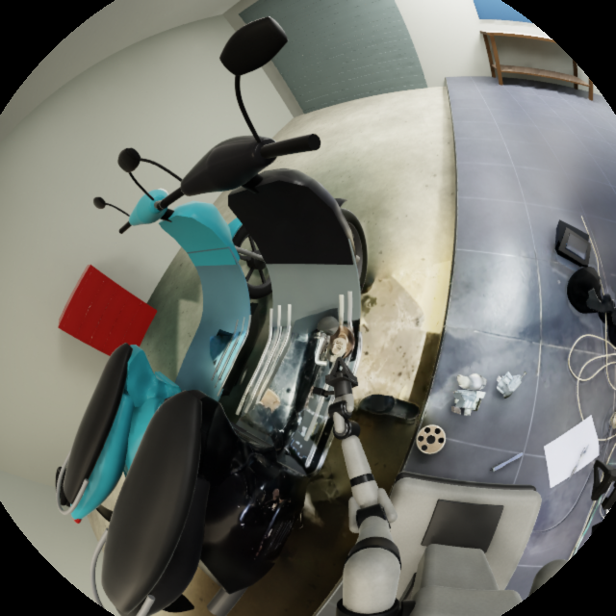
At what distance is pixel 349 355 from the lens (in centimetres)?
90.4

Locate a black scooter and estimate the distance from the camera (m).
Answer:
(179, 507), 0.393 m

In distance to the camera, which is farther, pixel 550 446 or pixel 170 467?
pixel 550 446

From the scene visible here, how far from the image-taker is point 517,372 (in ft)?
2.18

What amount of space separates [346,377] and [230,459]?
425 millimetres

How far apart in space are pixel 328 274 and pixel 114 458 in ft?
3.93

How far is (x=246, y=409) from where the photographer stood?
102.0 cm

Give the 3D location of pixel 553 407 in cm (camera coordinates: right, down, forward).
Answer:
(86.6, 35.1, 52.4)

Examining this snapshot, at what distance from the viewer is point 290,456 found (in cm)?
84.1

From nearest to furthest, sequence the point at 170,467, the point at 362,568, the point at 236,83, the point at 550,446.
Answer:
the point at 362,568 → the point at 236,83 → the point at 170,467 → the point at 550,446

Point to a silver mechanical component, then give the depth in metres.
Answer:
(470, 382), 0.701 metres

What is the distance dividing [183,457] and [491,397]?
3.134 ft

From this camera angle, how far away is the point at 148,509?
0.38m

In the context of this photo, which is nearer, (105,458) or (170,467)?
(170,467)

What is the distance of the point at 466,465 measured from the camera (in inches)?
23.87

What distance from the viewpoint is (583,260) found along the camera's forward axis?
59.5 centimetres

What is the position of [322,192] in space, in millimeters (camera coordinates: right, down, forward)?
(42, -328, 655)

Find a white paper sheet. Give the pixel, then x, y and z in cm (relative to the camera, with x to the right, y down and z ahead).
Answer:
[551,449], at (83.1, 48.4, 45.7)

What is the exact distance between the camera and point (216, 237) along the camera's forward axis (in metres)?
1.05

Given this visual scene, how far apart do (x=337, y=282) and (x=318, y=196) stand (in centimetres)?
34.9
